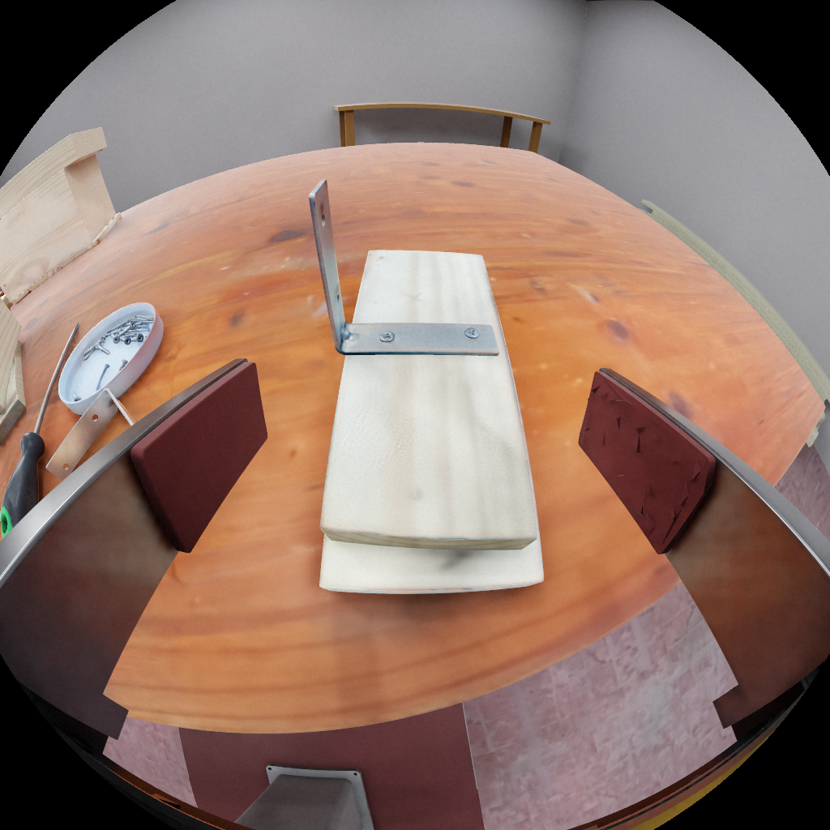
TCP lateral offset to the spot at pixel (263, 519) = 2.5 inches left.
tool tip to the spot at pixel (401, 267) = 4.4 inches.
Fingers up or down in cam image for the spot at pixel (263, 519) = Down.
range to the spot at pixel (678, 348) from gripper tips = 9.0 inches.
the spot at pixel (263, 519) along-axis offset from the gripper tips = 0.6 inches.
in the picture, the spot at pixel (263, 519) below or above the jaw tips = Below.
